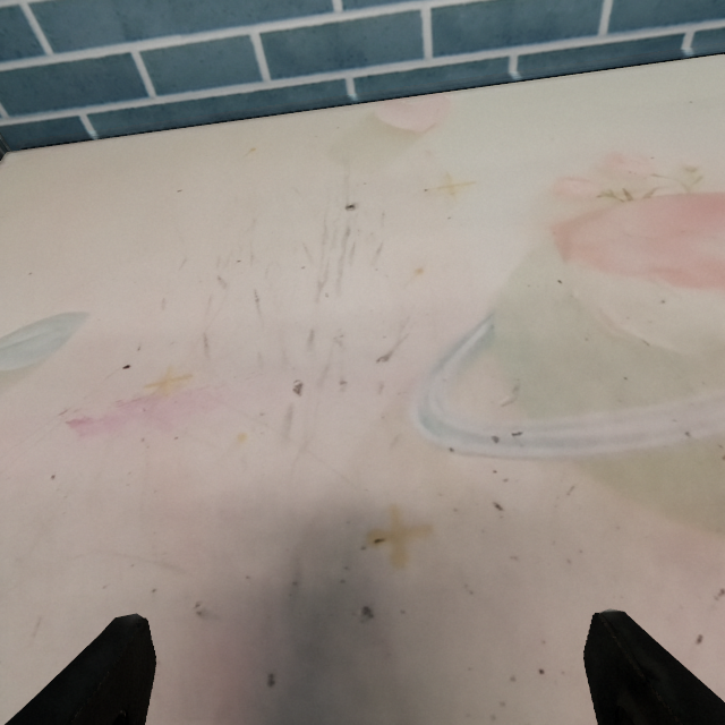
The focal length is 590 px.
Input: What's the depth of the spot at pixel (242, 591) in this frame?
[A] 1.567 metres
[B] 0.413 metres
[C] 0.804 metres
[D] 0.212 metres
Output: [D]
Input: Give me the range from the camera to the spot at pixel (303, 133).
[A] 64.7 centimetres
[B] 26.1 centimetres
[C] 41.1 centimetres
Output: [C]
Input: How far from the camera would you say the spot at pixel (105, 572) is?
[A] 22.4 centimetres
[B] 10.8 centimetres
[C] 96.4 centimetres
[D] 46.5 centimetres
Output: [A]
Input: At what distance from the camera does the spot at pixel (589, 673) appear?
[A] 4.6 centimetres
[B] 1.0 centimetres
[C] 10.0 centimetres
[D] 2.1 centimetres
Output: [C]
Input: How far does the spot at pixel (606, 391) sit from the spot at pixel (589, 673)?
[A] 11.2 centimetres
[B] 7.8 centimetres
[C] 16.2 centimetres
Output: [C]
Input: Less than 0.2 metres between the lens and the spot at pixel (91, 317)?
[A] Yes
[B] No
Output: [B]
